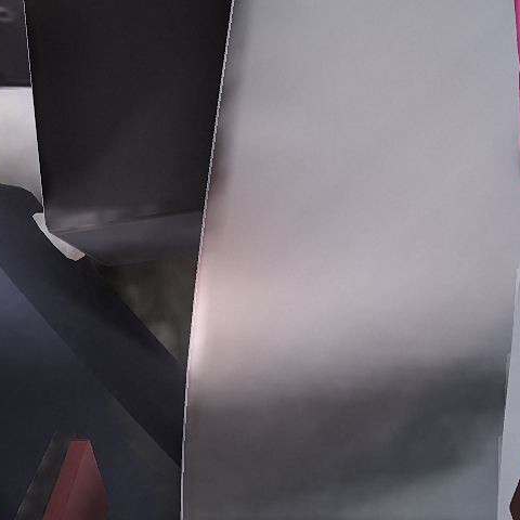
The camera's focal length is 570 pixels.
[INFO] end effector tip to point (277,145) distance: 72 millimetres
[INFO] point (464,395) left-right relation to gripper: right
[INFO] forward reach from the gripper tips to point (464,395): 23 millimetres
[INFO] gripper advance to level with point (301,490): 10 millimetres
